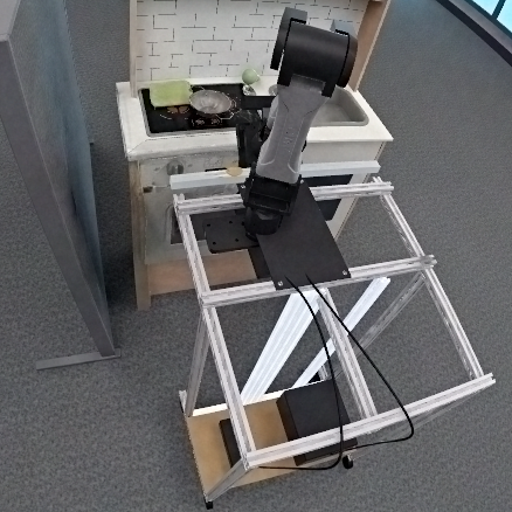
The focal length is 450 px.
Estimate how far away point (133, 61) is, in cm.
89.4
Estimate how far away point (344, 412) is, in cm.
115.0
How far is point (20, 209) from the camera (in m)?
1.600
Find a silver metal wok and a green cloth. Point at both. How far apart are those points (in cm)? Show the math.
Silver metal wok: pixel (213, 102), depth ≈ 98.2 cm
Green cloth: pixel (172, 89), depth ≈ 99.6 cm
Gap across the image ≈ 10.7 cm
Depth gap = 99.6 - 98.2 = 1.4 cm
Straight-line distance = √(gap across the image² + depth gap²) = √(10.7² + 1.4²) = 10.8 cm
